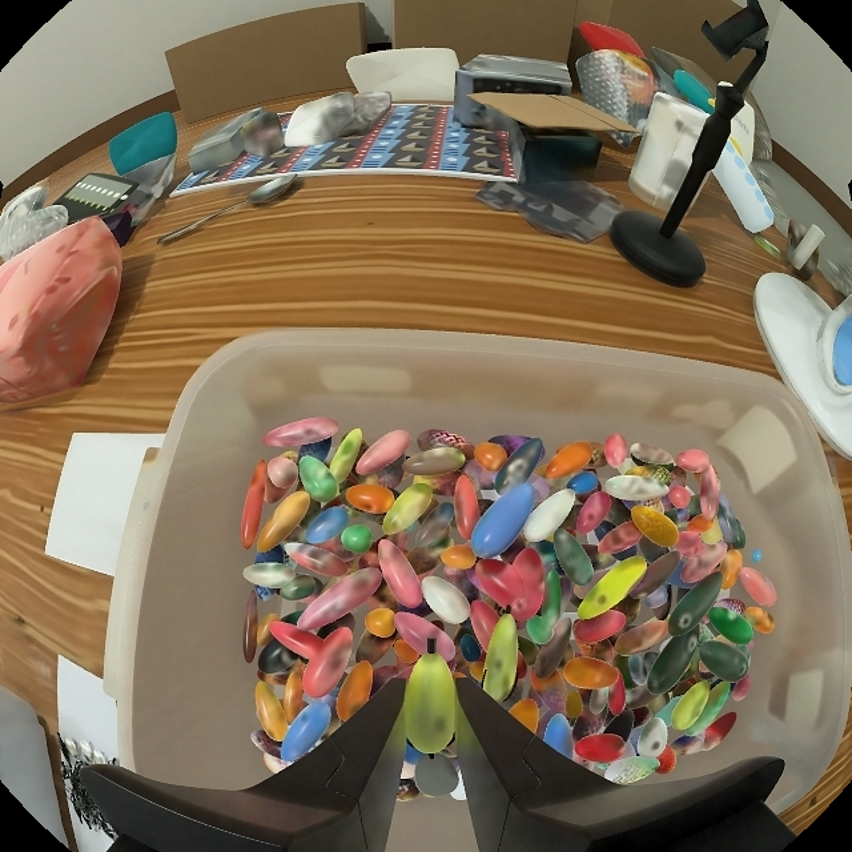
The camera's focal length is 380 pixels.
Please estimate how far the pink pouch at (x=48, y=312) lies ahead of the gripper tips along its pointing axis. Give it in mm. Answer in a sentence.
The forward distance from the fingertips along the gripper's axis to the pink pouch at (x=48, y=312) is 100mm.
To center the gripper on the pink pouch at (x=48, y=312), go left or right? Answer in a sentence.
For alignment with the pink pouch at (x=48, y=312), the direction of travel is left.
